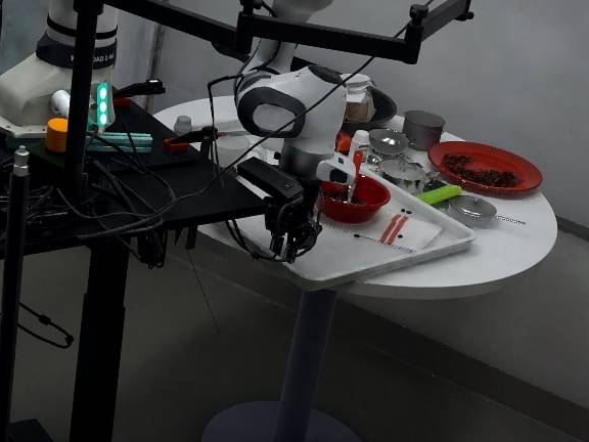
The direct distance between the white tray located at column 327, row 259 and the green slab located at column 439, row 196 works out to 0.39 m.
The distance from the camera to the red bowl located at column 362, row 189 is 2.44 m.
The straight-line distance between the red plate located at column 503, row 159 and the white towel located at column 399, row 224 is 0.51 m.
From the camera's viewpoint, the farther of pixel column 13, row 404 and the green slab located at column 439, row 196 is pixel column 13, row 404.
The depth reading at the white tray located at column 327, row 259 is 2.22 m.
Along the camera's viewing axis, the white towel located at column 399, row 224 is 2.40 m out.
